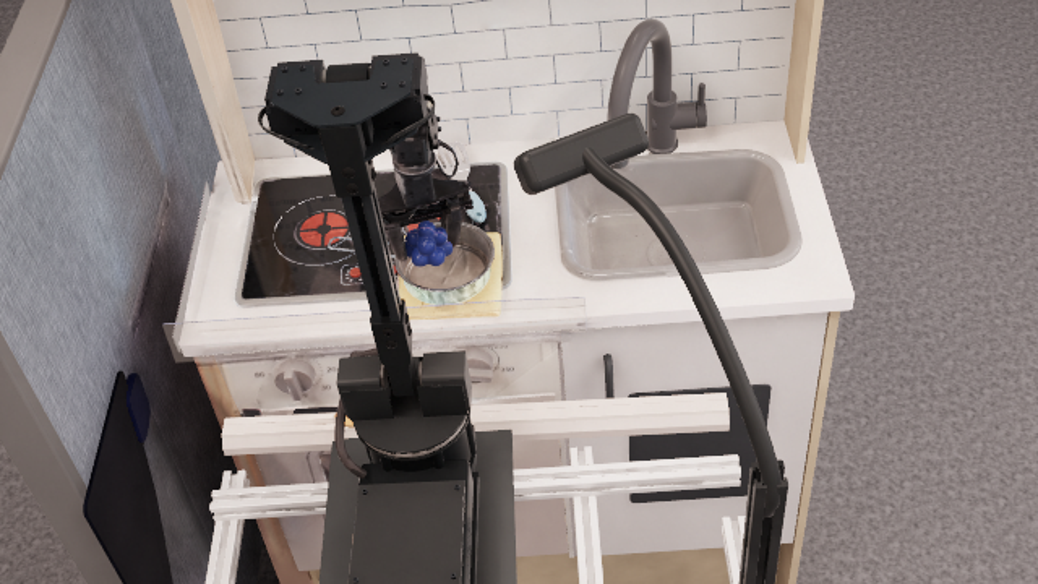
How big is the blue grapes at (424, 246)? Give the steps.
Real span ~ 4.5 cm
Opposite edges: (407, 255), (447, 235)
Span in pixels = sqrt((447 - 407)**2 + (255 - 235)**2) = 45 px
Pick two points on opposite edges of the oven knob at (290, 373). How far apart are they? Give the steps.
Real span ~ 4.2 cm
Opposite edges: (277, 363), (309, 389)
Span in pixels = sqrt((309 - 277)**2 + (389 - 363)**2) = 41 px
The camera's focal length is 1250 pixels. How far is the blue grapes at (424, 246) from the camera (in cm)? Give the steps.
Depth = focal length * real span / span in pixels = 1250 * 4.5 / 45 = 125.0 cm
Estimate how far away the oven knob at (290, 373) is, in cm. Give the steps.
Depth = focal length * real span / span in pixels = 1250 * 4.2 / 41 = 128.0 cm
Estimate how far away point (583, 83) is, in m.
1.354
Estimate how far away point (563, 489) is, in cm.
107.8
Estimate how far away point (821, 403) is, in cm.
133.1
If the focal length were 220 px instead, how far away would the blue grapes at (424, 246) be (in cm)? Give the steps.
Depth = focal length * real span / span in pixels = 220 * 4.5 / 45 = 22.0 cm
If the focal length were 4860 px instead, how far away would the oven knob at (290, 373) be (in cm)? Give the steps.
Depth = focal length * real span / span in pixels = 4860 * 4.2 / 41 = 497.9 cm
